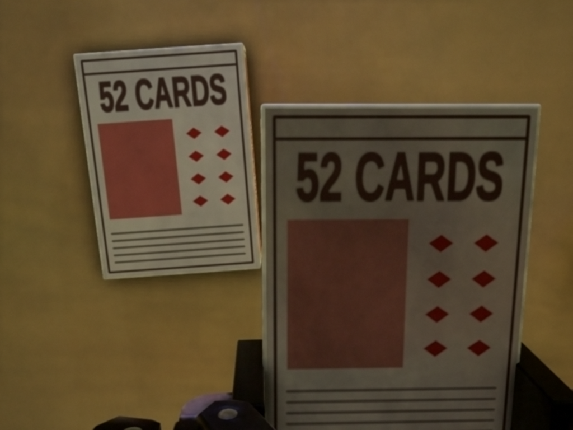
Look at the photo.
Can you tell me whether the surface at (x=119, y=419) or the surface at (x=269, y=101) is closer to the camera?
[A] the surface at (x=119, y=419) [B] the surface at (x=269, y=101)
A
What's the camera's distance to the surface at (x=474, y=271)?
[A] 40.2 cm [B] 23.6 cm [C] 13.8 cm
C
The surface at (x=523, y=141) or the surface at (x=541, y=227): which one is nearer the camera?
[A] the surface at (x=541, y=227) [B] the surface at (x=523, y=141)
B
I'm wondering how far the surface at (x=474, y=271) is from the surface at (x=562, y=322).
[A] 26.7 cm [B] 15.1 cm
B
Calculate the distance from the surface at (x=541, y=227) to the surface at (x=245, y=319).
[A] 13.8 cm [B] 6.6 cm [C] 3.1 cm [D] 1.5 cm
A
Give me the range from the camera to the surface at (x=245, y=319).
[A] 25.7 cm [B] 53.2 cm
A
